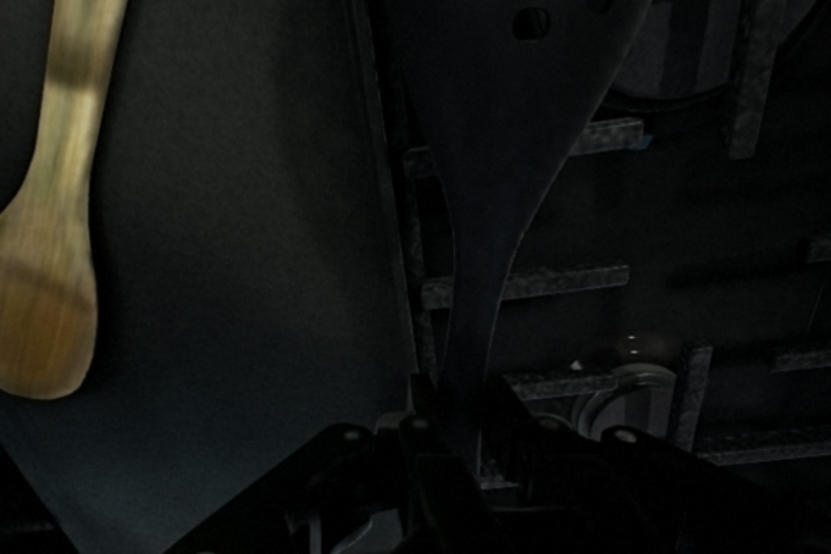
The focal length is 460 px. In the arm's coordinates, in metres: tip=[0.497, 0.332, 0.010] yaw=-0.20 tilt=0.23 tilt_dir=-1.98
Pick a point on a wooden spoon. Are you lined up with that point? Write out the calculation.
Wooden spoon: pixel (20, 304)
Going straight down, the gripper lands at: (433, 287)
Error right in the picture ≈ -0.190 m
Error up in the picture ≈ 0.004 m
Picture right, in the arm's axes = (cos(yaw), sin(yaw)) = (cos(-0.20), sin(-0.20)) = (0.980, -0.199)
Picture up, in the arm's axes = (-sin(yaw), cos(yaw)) = (0.199, 0.980)
Move = error right * picture right + error up * picture up = -0.190 * (0.980, -0.199) + 0.004 * (0.199, 0.980) = (-0.185, 0.042) m
Goal = tip + move = (0.497, 0.332) + (-0.185, 0.042) = (0.312, 0.374) m
Length of the move = sqrt((-0.185)^2 + 0.042^2) = 0.190 m
Lined up (within 0.02 m)? 0.190 >= 0.02, so no
